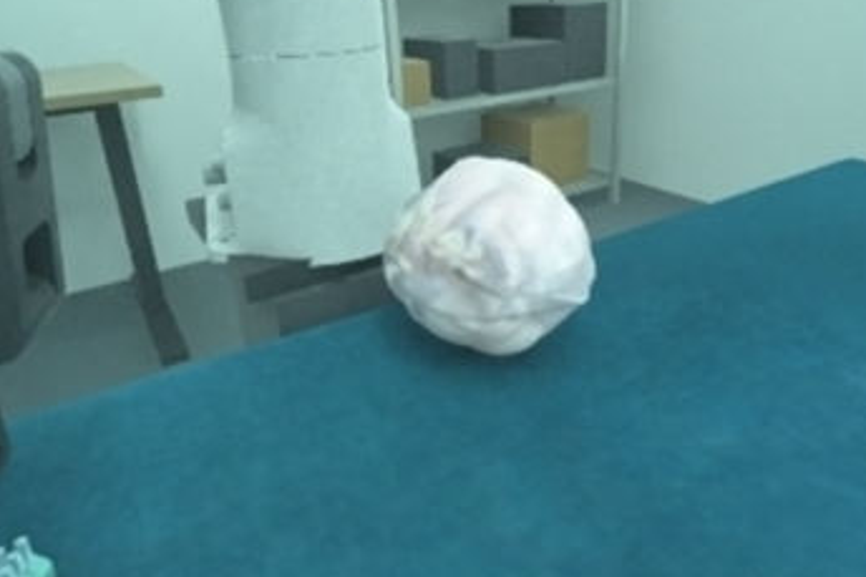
1. What's the range from the camera to the pinkish-white lumpy ball at (479, 285), in inches?
11.8
2. Width of the pinkish-white lumpy ball at (479, 285) please. Measure in inches.
3.9
